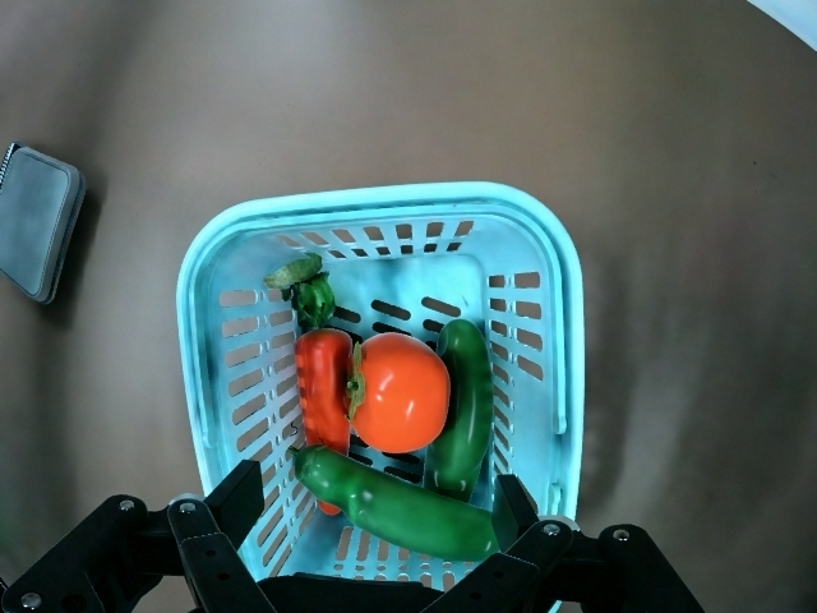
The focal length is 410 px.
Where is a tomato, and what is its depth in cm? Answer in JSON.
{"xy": [409, 411], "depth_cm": 24.4}
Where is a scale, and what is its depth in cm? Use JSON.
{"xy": [36, 245], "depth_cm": 29.7}
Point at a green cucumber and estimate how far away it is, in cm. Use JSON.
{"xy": [346, 489], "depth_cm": 27.0}
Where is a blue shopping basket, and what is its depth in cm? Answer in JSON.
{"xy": [234, 249], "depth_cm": 19.7}
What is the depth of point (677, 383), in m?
0.333
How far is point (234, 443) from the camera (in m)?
0.205
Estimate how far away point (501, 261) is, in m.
0.263
